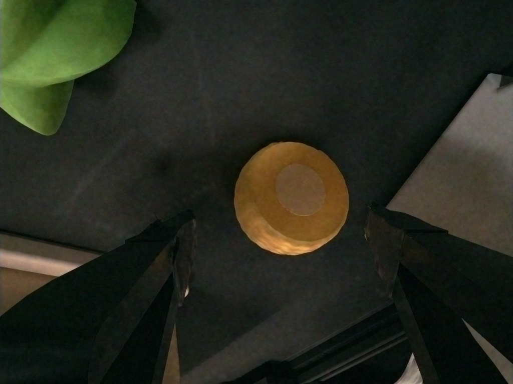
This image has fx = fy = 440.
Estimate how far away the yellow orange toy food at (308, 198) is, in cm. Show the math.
Real size ≈ 3.8 cm
Opposite edges: (234, 196), (348, 200)
Apparent size = sqrt((348 - 234)^2 + (200 - 196)^2) = 114 px
Distance = focal length * real size / apparent size = 440 * 3.8 / 114 = 14.7 cm
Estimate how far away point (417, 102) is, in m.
0.16
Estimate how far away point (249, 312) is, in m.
0.26
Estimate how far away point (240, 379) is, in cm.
35.4
